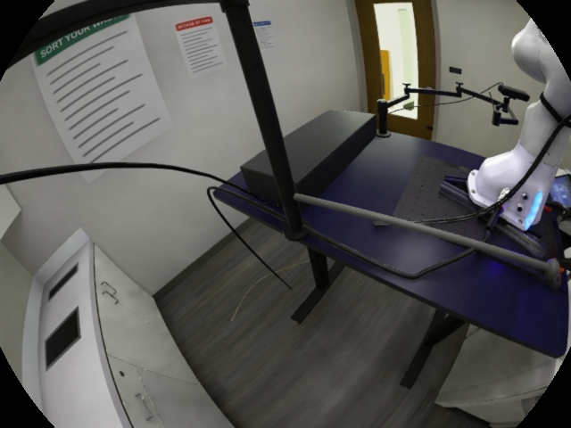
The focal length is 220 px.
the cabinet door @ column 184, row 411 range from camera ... 0.59 m
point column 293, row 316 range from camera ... 1.25 m
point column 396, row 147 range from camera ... 0.64 m
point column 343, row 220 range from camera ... 0.46 m
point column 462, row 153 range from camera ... 0.54 m
